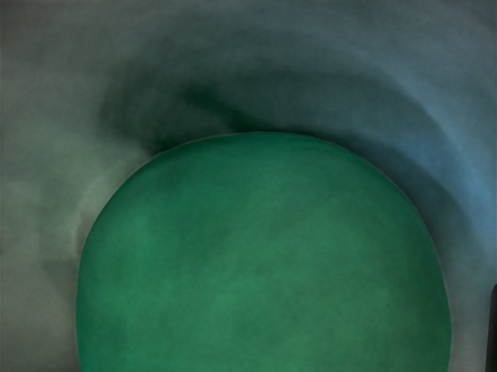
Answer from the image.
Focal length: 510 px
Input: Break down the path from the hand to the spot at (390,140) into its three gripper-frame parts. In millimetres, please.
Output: 30 millimeters right, 29 millimeters up and 15 millimeters forward
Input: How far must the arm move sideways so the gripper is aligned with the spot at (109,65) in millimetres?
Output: 21 millimeters left
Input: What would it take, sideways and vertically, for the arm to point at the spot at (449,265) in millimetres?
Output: 45 millimeters right and 2 millimeters up
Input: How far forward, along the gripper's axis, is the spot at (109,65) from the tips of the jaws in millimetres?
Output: 7 millimeters
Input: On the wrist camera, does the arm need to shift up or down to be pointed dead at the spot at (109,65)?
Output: up
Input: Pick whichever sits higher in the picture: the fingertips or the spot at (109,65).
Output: the spot at (109,65)
